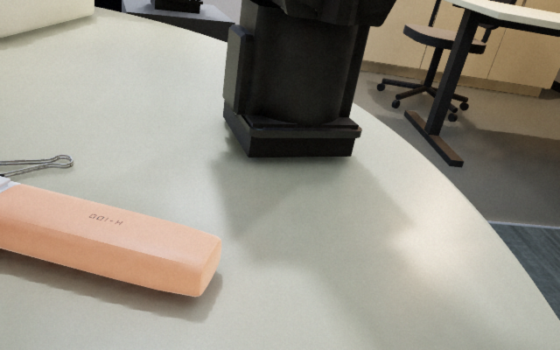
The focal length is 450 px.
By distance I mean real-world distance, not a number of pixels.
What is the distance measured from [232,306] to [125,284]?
1.36 inches

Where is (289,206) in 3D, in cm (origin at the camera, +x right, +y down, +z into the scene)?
(0.4, 1.4, 20.2)

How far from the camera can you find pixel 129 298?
13.9 centimetres

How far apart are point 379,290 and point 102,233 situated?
0.311 ft

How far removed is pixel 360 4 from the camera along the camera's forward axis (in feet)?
0.66

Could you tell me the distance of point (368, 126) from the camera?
31.4 cm

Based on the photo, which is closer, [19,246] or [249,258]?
[19,246]

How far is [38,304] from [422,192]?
0.18m

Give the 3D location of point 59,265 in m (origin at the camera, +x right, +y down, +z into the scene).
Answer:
(-0.071, 0.029, 0.147)

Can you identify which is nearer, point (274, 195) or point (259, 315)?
point (259, 315)

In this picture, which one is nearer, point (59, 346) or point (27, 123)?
point (59, 346)

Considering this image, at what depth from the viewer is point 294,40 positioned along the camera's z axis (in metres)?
0.22

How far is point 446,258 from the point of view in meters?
0.18

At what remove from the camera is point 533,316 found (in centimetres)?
16.1

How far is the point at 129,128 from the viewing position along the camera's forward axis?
0.25 m

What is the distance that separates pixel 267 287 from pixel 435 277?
66mm

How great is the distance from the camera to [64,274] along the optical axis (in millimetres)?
144
